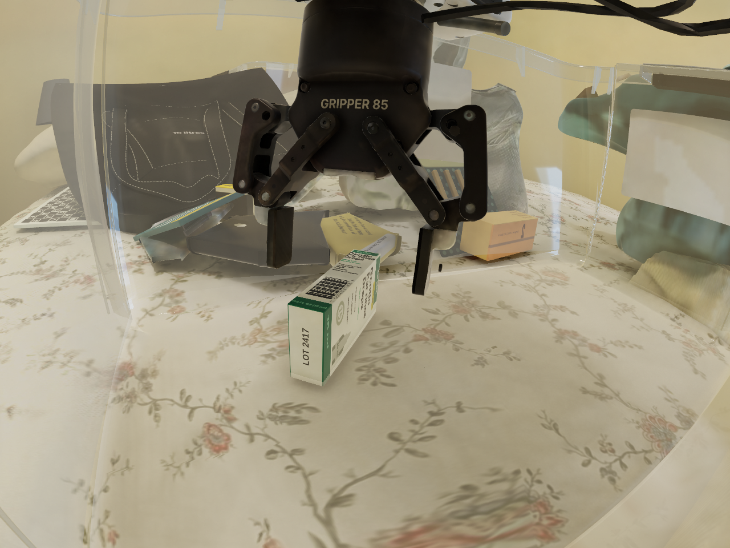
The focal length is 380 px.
the small white box at pixel <316, 348> distance from viewpoint:
202 mm.
point <418, 203> distance from viewpoint:
191 mm.
farther object (point <564, 45> | point <613, 54>):
Point <564, 45>.
depth reading for point <373, 136>:
185 mm.
point <349, 269> rearward offset from point <347, 62>:
87 mm.
